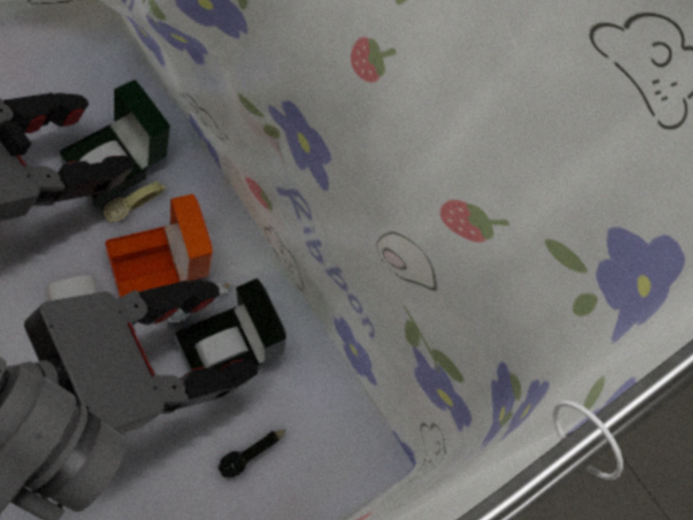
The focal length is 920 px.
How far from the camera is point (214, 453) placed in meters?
1.388

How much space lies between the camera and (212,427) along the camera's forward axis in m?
1.401

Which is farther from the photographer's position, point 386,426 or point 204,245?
point 386,426

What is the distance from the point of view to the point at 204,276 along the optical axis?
1.437 m

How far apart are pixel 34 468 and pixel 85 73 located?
3.268 feet

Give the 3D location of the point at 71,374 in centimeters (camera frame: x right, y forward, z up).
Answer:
(-32.5, 108.7, -13.5)

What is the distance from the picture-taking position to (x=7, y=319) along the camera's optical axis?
1.400m

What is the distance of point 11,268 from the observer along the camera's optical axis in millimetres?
1430

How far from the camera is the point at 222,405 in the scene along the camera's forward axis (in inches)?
55.76

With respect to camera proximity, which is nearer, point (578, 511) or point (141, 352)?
point (141, 352)

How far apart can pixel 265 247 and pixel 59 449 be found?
80.8 cm

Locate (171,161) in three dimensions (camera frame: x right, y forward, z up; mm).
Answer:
(-296, 1547, 165)

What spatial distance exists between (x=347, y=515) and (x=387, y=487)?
0.077 metres

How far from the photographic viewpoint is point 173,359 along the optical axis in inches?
56.20

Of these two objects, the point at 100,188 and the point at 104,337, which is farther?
the point at 100,188

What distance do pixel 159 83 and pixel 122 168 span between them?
283mm

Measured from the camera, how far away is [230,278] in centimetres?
149.3
